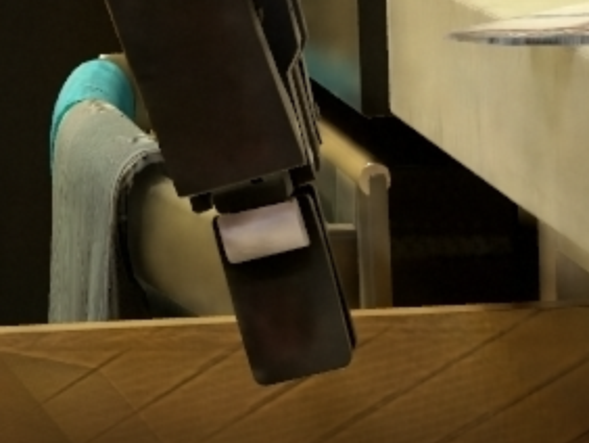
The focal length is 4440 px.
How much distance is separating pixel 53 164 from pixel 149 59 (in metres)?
0.69

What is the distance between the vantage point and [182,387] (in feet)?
3.72

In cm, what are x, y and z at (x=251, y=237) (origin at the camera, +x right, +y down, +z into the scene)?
(-0.9, 0.3, 91.2)

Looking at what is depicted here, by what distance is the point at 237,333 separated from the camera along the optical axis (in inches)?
44.65

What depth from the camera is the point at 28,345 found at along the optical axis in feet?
3.71

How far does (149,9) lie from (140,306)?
19.19 inches

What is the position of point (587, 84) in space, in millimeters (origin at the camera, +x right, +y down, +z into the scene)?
(55, -26, 838)

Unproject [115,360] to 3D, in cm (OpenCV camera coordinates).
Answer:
(-4.6, 3.5, 113.2)

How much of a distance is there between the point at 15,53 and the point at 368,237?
1.37 m

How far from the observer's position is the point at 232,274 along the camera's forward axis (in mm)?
924

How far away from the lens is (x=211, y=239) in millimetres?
1243

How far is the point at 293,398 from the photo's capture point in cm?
113.7

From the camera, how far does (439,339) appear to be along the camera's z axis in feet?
3.74

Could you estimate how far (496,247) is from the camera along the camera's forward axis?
1.20 meters

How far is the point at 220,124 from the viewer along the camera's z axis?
890 millimetres

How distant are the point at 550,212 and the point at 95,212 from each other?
0.51 meters
